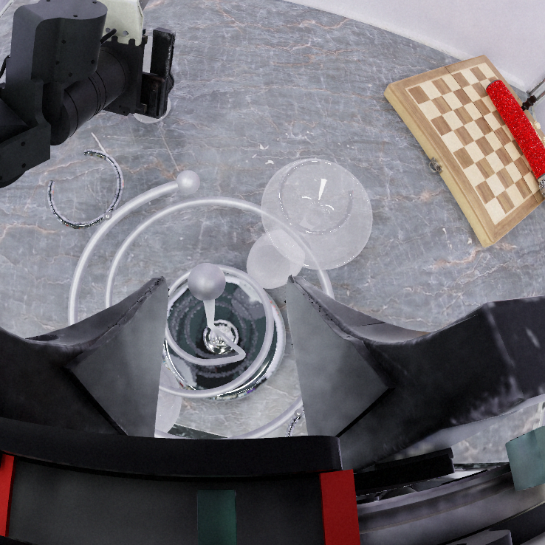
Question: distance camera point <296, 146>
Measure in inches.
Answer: Estimated at 19.3 in.

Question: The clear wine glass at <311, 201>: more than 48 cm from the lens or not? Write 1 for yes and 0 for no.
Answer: 0

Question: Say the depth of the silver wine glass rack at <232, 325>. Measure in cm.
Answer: The depth is 41.1 cm.

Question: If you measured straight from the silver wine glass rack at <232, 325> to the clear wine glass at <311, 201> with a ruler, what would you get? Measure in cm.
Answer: Close to 22.8 cm.

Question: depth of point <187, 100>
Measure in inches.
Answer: About 19.0 in from the camera.

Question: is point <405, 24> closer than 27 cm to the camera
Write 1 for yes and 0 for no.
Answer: 0

